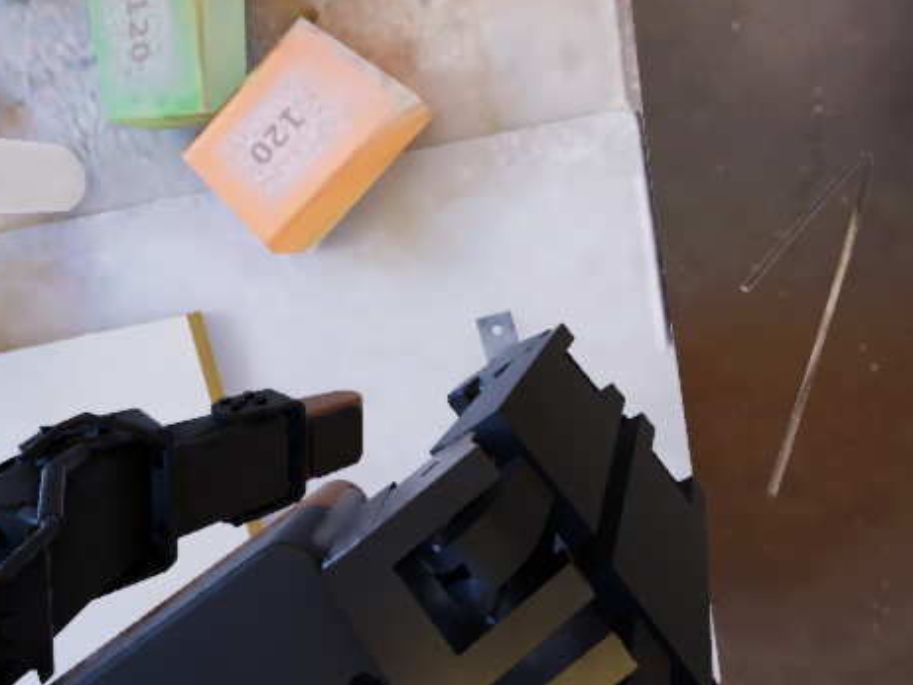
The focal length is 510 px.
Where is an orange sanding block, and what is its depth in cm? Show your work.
Pixel: (277, 147)
Opposite edges: (235, 212), (369, 63)
Apparent size = sqrt((369 - 235)**2 + (212 - 63)**2) = 200 px
Real size ~ 8.8 cm
Depth = focal length * real size / apparent size = 510 * 8.8 / 200 = 22.4 cm
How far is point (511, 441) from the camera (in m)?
0.085
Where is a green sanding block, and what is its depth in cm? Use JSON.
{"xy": [180, 62], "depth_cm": 23.6}
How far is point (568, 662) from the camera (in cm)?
6.8
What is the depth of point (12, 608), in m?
0.096
